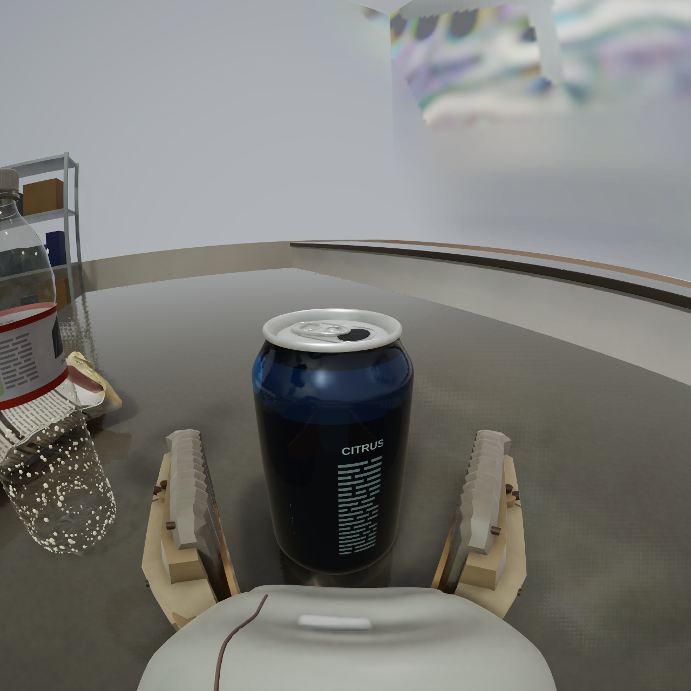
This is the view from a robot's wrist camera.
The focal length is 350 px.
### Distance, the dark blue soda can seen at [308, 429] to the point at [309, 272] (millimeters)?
1341

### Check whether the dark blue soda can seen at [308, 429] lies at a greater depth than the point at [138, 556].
No.

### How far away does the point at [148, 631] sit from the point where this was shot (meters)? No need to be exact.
0.10

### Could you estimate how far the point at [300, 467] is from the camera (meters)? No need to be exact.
0.12

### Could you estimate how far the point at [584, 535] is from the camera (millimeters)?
155

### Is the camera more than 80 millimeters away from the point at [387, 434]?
Yes.

